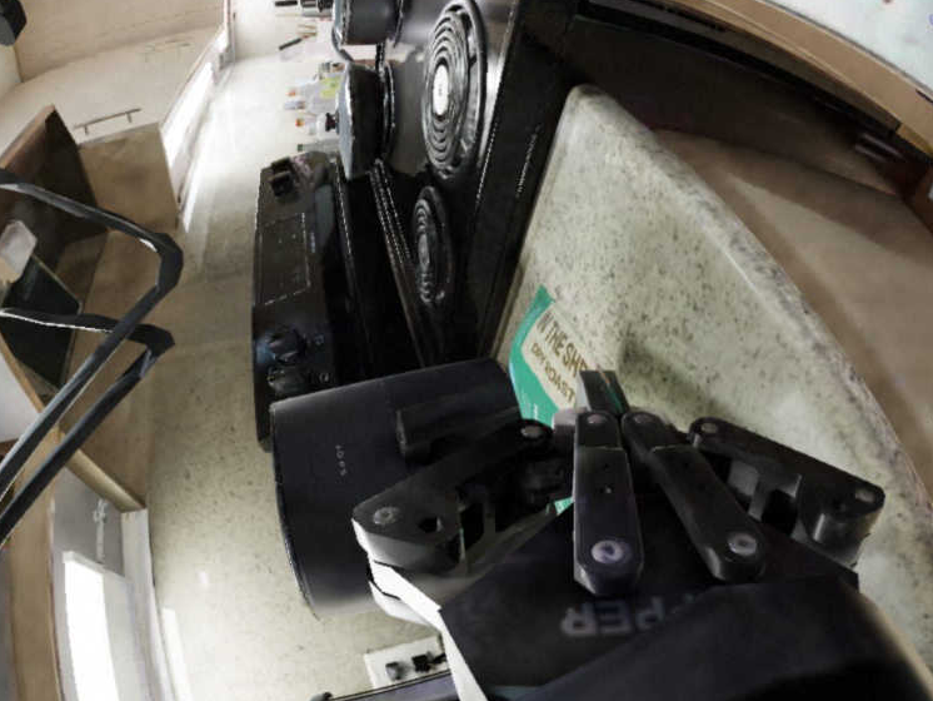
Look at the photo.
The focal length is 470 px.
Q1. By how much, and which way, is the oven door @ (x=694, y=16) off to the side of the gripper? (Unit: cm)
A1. 12.4 to the right

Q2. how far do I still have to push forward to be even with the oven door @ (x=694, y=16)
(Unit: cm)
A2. 24.4

